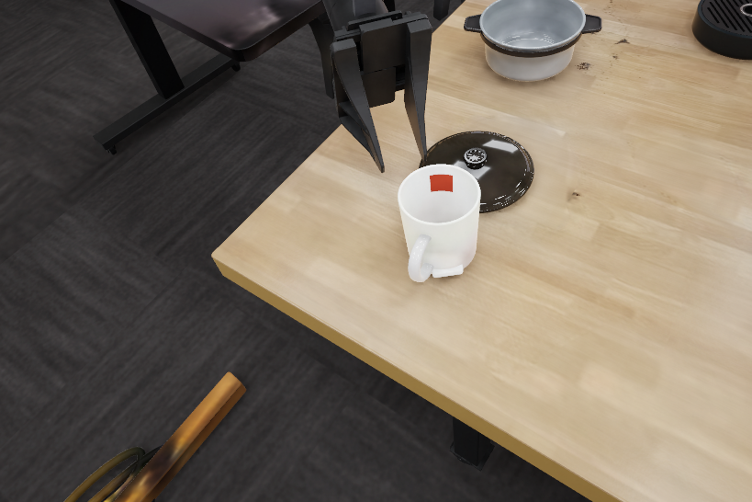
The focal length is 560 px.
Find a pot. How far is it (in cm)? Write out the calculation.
Location: (510, 24)
Opposite edges: (487, 62), (575, 2)
Size in pixels = √((575 - 487)² + (62 - 2)²) = 107 px
True size ≈ 12.8 cm
Distance = focal length · true size / size in pixels = 560 · 12.8 / 107 = 67.0 cm
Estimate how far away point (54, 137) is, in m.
1.980
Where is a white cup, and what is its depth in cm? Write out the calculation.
Location: (454, 197)
Opposite edges: (434, 164), (451, 275)
Size in pixels = √((451 - 434)² + (275 - 164)²) = 112 px
True size ≈ 10.4 cm
Distance = focal length · true size / size in pixels = 560 · 10.4 / 112 = 52.0 cm
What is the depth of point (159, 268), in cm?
152.9
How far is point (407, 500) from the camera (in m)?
1.076
